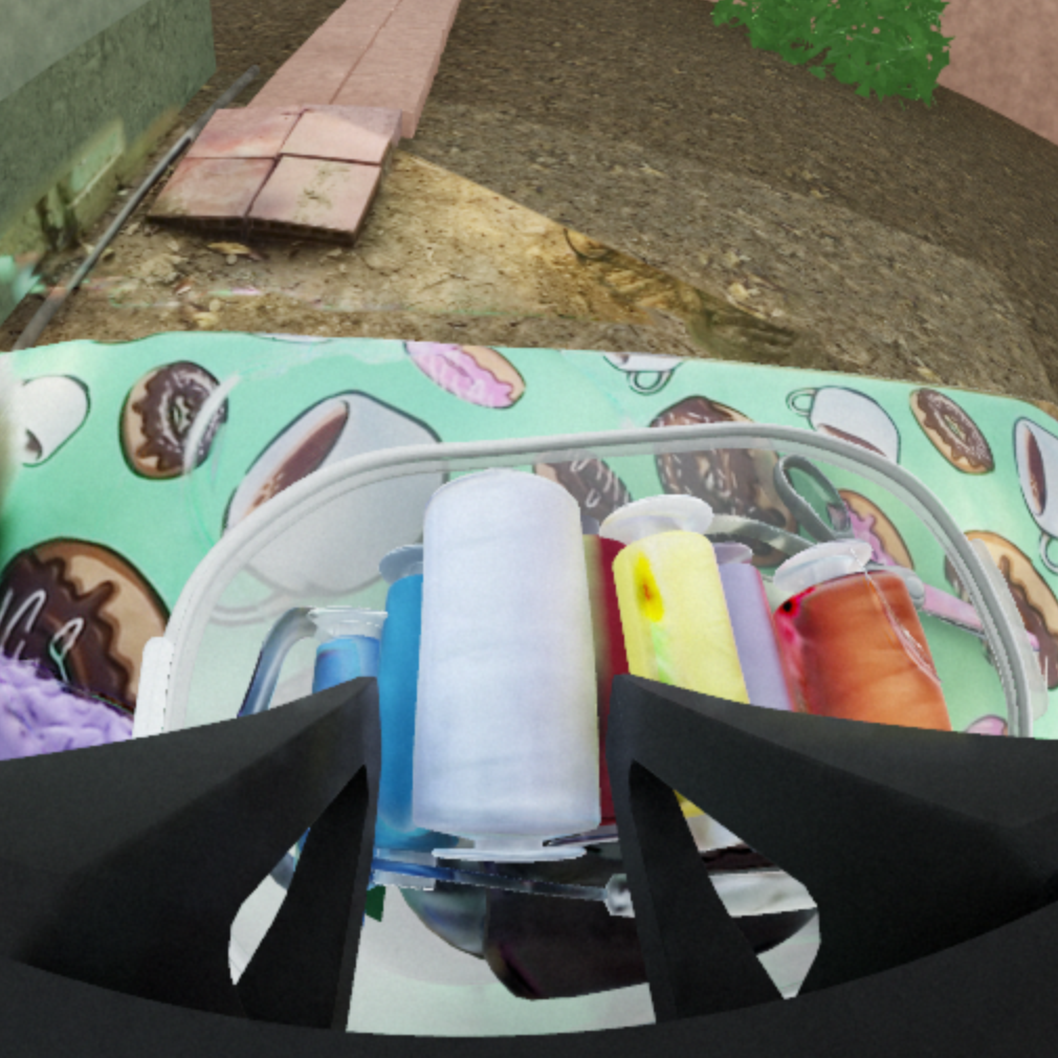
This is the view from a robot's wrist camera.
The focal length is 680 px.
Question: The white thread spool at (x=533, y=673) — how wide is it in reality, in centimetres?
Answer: 3 cm

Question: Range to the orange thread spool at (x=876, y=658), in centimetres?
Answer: 10 cm

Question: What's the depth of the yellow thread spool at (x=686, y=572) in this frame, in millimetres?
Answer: 114 mm

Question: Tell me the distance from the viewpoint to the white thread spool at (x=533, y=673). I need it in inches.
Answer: 4 in

